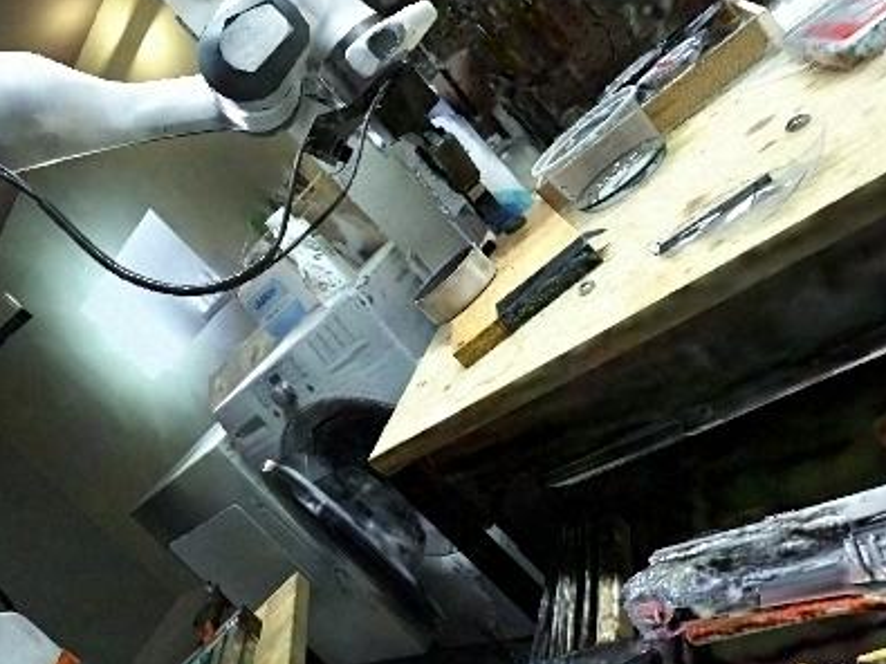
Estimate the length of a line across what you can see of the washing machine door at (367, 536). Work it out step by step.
Real size: about 17.7 cm
Edge pixels: (338, 566), (401, 503)
Size in pixels = sqrt((401 - 338)^2 + (566 - 503)^2) = 89 px
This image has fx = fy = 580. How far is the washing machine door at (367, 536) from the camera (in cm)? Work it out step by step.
Depth = focal length * real size / size in pixels = 580 * 17.7 / 89 = 115.3 cm
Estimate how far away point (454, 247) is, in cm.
108.6
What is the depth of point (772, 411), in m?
0.500
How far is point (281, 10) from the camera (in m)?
0.533
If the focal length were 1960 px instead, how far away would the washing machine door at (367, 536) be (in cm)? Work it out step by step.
Depth = focal length * real size / size in pixels = 1960 * 17.7 / 89 = 389.8 cm
